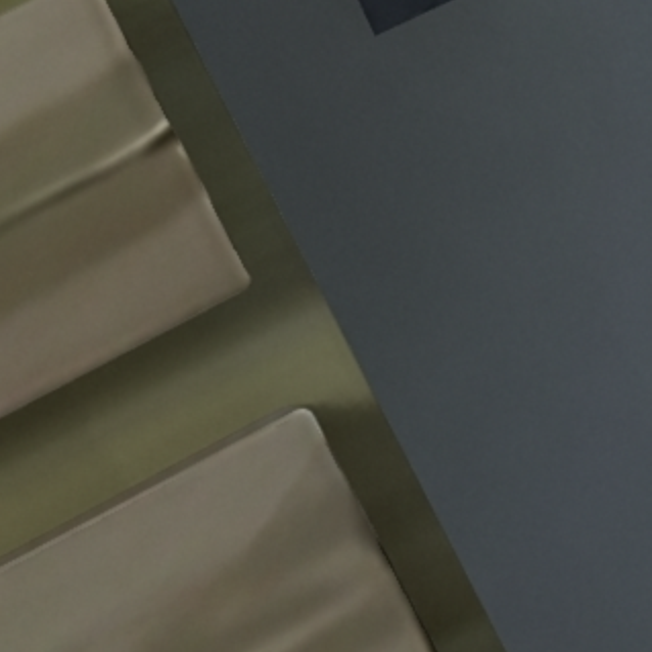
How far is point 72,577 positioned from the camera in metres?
1.229

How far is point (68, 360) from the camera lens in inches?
47.04

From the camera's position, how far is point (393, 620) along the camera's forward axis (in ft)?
4.057

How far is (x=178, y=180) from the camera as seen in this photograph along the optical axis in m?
1.198

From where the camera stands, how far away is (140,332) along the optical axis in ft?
3.926

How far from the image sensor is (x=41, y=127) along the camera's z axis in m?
1.195

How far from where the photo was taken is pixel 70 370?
1.195 metres

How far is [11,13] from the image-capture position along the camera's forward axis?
119.5cm

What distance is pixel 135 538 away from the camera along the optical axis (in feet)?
4.036
